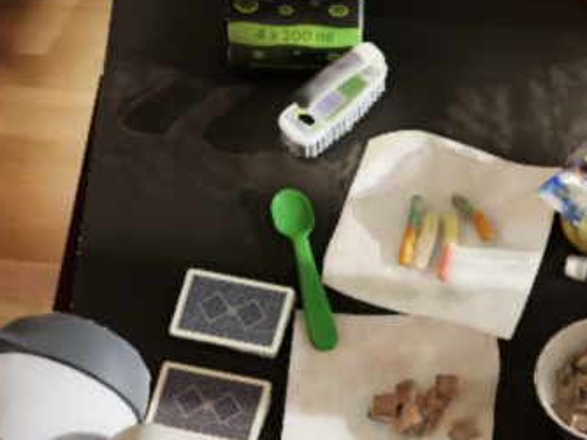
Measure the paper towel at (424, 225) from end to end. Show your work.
True size ≈ 16.7 cm
Edge pixels: (344, 204), (543, 256)
Apparent size = √((543 - 344)² + (256 - 204)²) = 206 px
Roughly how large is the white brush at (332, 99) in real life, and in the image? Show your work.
True size ≈ 10.9 cm
Edge pixels: (287, 145), (381, 51)
Apparent size = √((381 - 287)² + (145 - 51)²) = 133 px
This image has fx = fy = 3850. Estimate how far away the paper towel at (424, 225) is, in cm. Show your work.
Depth = focal length · true size / apparent size = 3850 · 16.7 / 206 = 312.1 cm
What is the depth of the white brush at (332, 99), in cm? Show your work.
Depth = focal length · true size / apparent size = 3850 · 10.9 / 133 = 315.5 cm
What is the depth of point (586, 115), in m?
3.190
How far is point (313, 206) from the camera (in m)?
3.144
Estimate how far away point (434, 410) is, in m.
3.025
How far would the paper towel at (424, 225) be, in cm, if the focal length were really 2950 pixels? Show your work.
Depth = focal length · true size / apparent size = 2950 · 16.7 / 206 = 239.2 cm
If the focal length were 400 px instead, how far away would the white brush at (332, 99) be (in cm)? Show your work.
Depth = focal length · true size / apparent size = 400 · 10.9 / 133 = 32.8 cm
